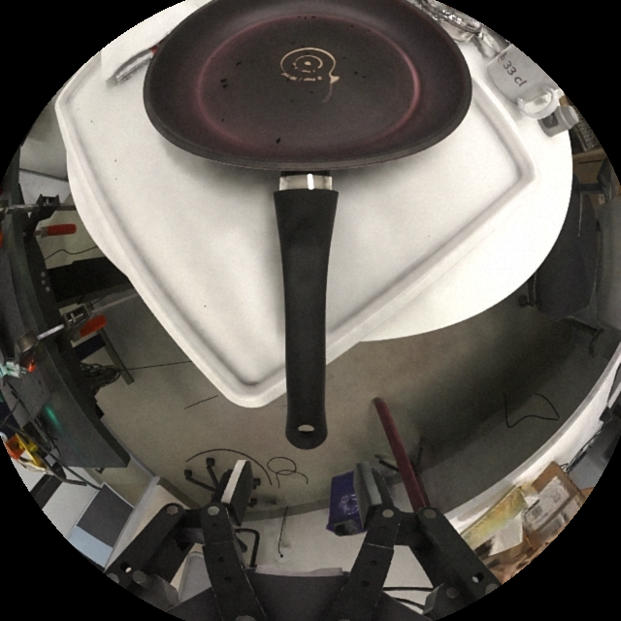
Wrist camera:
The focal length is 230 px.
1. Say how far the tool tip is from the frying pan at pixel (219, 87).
About 341mm from the frying pan at pixel (219, 87).
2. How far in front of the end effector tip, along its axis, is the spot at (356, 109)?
About 56mm along the axis.
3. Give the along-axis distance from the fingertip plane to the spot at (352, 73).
46mm ahead.
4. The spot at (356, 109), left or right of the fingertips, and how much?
Something like 48mm right.
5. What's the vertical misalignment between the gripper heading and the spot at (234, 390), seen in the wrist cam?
12mm up relative to the gripper axis.
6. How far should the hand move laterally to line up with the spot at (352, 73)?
Maybe 47mm right.
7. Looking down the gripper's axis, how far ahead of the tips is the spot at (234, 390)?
Approx. 93mm.
